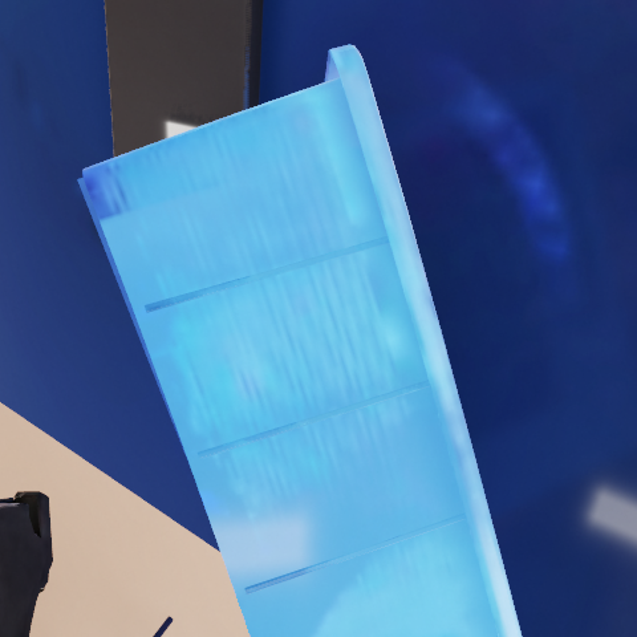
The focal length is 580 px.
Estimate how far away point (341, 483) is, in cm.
10.7
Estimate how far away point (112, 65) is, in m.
0.21
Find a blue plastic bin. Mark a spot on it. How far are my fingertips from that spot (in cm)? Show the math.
Where the fingertips would meet: pixel (410, 545), depth: about 6.7 cm
Blue plastic bin: pixel (301, 313), depth: about 10.2 cm
Ahead = object depth - fingertip depth = 10.2 - 6.7 = 3.5 cm
Right of the fingertips: about -1.5 cm
Down from the fingertips: about -2.7 cm
Total distance = sqrt(ahead^2 + right^2 + down^2) = sqrt(3.5^2 + (-1.5)^2 + (-2.7)^2) = 4.7 cm
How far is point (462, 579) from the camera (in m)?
0.11
